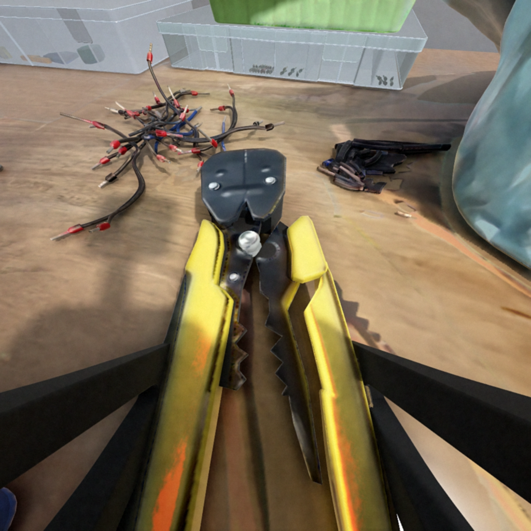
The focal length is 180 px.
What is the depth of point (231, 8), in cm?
21.2
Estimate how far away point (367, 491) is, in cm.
4.5
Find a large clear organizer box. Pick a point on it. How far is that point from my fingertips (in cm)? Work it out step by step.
Where the fingertips would meet: at (262, 356), depth ≈ 7.0 cm
Large clear organizer box: at (362, 68), depth ≈ 21.7 cm
Ahead = object depth − fingertip depth = 21.7 − 7.0 = 14.7 cm
Right of the fingertips ≈ 11.9 cm
Down from the fingertips ≈ -27.5 cm
Total distance = √(ahead² + right² + down²) = √(14.7² + 11.9² + (-27.5)²) = 33.4 cm
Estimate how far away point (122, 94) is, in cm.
22.4
